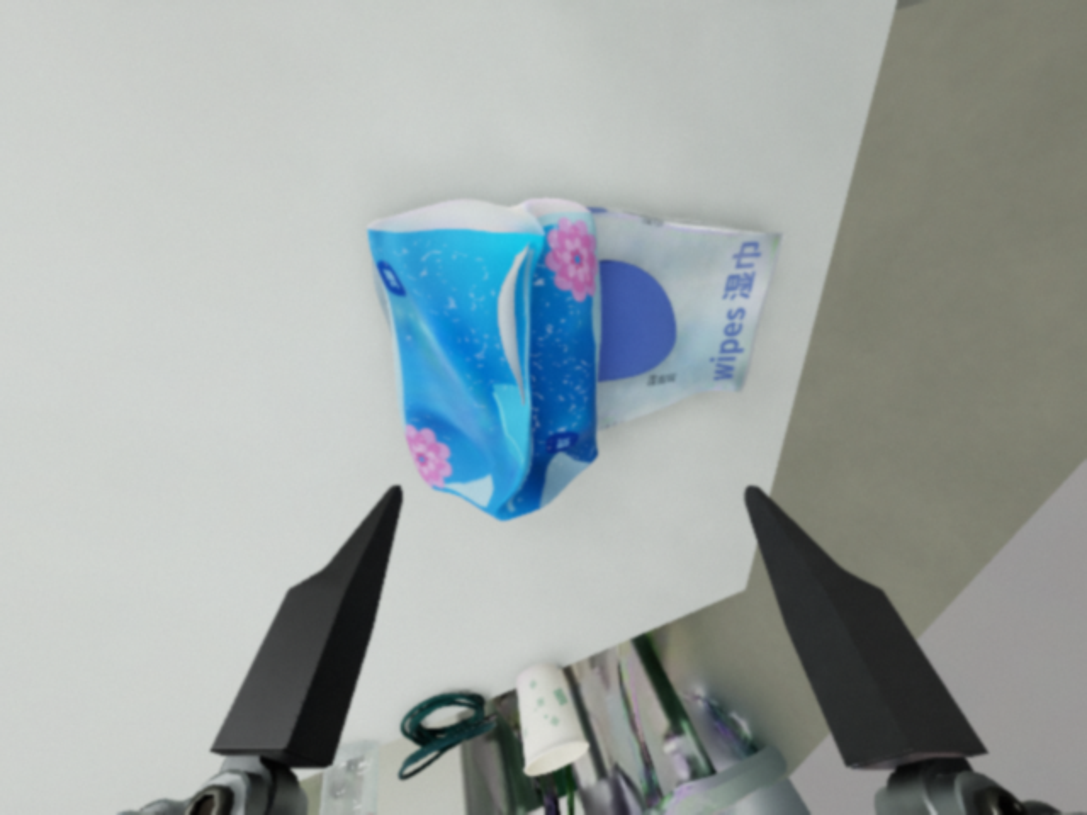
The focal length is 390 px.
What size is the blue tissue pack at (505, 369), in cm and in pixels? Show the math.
Physical span ≈ 14.6 cm
Edge pixels: (476, 200), (531, 512)
Span in the image = √((531 - 476)² + (512 - 200)²) = 317 px
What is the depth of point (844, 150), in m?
0.23
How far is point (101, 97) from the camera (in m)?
0.13
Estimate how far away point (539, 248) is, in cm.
13.6
